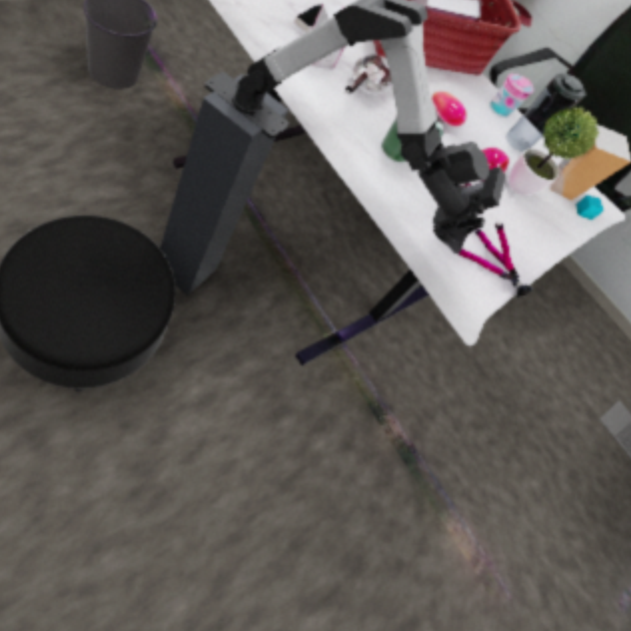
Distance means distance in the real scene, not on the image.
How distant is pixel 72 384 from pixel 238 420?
0.464 m

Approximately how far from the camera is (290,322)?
1.876 meters

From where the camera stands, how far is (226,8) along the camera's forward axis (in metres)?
1.381

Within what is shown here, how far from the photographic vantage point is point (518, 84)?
4.888ft

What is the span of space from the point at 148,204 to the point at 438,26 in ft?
3.442

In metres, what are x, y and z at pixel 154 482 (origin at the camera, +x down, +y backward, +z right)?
(0.407, -1.515, -0.414)

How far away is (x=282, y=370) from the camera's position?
5.875 ft

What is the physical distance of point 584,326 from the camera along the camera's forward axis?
2.374 metres

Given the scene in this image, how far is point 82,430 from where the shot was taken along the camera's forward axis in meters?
1.499

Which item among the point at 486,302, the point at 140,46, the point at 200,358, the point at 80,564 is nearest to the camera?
the point at 486,302

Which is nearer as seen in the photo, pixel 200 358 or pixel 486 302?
pixel 486 302

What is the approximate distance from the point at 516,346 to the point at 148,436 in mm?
1339

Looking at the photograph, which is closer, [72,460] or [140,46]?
[72,460]

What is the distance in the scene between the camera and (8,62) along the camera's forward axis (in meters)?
1.913

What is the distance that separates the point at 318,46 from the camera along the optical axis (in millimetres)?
1018

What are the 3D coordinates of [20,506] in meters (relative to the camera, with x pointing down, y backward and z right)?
(0.431, -1.378, -0.691)

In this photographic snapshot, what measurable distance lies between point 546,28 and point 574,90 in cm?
100.1
